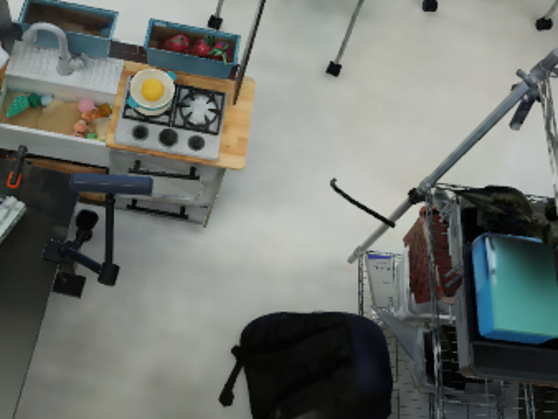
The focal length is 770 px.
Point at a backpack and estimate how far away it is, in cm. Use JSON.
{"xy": [327, 352], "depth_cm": 221.2}
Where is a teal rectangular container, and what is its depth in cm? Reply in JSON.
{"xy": [165, 55], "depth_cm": 212.5}
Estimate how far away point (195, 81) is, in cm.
225.4
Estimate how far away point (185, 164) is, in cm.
218.1
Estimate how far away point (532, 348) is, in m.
1.729
